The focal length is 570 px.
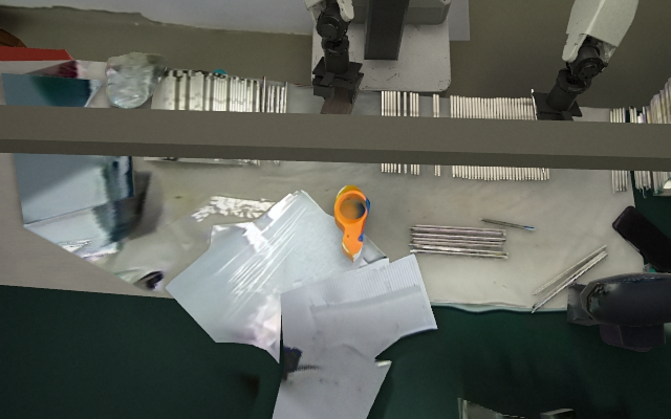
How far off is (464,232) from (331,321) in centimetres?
39.0

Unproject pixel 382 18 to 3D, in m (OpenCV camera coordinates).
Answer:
(0.149, -0.612, 1.831)

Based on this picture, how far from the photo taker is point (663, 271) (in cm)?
137.3

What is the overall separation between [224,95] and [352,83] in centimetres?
36.7

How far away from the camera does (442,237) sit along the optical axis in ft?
4.58

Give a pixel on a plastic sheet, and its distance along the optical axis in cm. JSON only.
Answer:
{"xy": [225, 273], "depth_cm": 137.3}

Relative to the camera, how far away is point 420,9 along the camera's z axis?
6.644 feet

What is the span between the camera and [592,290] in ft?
4.04

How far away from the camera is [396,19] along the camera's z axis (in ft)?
6.02

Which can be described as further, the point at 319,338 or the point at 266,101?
the point at 266,101

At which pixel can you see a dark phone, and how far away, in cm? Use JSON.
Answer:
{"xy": [645, 228], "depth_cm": 140.3}

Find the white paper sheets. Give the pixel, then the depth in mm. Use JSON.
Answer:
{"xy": [321, 342], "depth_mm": 1317}

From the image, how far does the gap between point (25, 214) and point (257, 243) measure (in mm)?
573

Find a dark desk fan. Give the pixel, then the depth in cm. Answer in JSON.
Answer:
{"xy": [632, 313], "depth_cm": 115.3}

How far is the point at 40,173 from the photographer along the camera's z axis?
4.698ft

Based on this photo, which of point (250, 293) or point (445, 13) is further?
point (445, 13)

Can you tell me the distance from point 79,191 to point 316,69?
0.66 metres

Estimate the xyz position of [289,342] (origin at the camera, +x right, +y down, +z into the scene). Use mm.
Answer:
(-105, 305, 1315)

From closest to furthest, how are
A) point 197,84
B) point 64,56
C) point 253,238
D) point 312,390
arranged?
1. point 312,390
2. point 253,238
3. point 197,84
4. point 64,56

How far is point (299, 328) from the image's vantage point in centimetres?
132.5

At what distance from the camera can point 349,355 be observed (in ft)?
4.29
